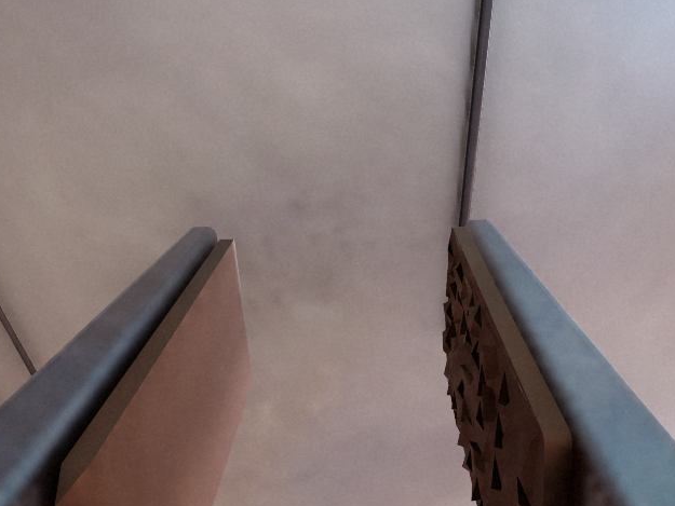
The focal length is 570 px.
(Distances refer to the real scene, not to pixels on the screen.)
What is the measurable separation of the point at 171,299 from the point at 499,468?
0.128ft

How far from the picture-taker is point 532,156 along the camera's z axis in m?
0.144

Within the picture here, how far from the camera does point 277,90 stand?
0.142 meters

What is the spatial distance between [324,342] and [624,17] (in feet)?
0.372

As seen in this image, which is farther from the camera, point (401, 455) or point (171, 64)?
point (401, 455)

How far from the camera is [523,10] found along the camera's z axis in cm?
13.2

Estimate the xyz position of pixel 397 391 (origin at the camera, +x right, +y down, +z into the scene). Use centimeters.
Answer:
(1.9, 4.3, 17.1)

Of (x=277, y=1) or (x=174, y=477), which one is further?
(x=277, y=1)

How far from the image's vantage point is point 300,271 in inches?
6.24

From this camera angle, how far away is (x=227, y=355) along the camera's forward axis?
0.249ft

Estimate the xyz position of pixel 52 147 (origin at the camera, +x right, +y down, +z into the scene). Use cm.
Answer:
(-7.0, -2.6, 15.0)

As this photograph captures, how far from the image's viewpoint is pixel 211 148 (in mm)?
148

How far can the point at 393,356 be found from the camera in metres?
0.167

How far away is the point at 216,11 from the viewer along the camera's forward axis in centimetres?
13.7

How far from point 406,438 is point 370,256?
6.4cm

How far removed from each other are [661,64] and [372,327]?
0.329 feet

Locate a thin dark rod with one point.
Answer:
(481, 71)

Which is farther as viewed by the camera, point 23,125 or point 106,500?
point 23,125
